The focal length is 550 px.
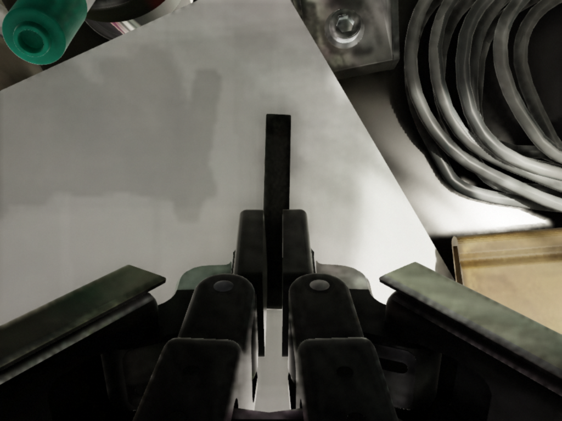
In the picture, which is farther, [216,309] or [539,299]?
[539,299]

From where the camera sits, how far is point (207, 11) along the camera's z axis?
203 mm

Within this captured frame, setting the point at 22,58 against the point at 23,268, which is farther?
the point at 23,268

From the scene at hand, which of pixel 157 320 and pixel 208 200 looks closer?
pixel 157 320

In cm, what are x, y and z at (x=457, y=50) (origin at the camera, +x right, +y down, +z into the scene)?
(6.9, -6.3, 21.6)

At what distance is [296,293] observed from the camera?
105 millimetres

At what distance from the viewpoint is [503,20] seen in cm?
20.8

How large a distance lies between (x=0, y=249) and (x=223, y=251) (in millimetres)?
73

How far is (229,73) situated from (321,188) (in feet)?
0.177

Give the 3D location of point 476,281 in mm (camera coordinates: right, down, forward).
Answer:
(65, 24, 184)

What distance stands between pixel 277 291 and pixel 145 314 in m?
0.057

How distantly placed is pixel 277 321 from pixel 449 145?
0.101 m

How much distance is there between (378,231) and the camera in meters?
0.200

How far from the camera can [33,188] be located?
0.187 m

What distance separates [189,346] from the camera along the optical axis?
0.275ft

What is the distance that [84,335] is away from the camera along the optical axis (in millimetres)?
91

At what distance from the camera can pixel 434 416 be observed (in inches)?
4.18
